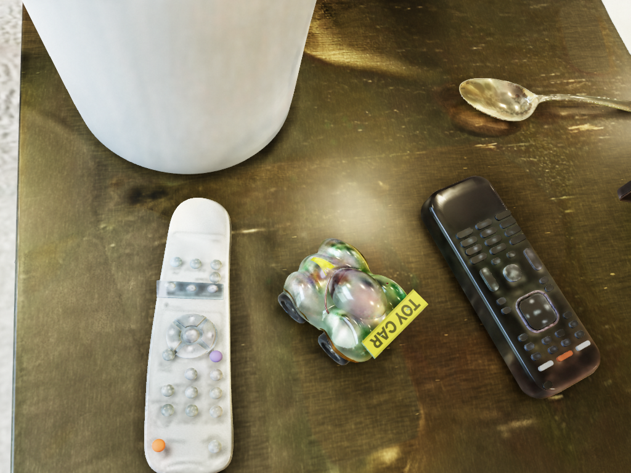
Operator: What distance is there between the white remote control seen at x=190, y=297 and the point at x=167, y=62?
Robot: 13.5 cm
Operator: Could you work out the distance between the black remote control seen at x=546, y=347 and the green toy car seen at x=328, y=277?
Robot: 15.2 cm
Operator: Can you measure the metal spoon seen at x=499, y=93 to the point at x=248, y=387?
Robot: 31.6 cm
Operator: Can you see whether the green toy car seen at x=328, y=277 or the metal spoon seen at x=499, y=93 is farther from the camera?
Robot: The metal spoon
